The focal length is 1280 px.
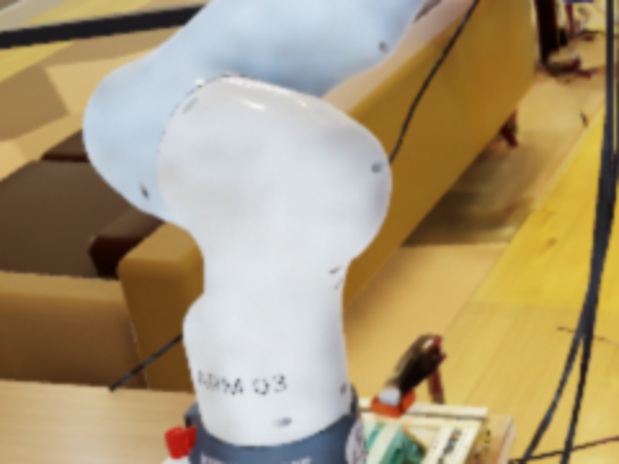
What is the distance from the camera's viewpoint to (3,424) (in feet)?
4.52

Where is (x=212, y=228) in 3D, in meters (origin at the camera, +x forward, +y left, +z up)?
(0.809, 0.058, 0.001)

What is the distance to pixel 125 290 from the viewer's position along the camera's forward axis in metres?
2.43

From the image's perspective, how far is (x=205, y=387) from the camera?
904mm

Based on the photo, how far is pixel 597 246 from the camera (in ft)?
2.44

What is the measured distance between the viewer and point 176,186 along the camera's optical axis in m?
0.83

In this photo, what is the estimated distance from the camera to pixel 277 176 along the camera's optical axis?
0.76m

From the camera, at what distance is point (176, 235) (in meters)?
2.48

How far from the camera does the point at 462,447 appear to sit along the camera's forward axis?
113.7cm

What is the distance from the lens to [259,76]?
2.896 feet
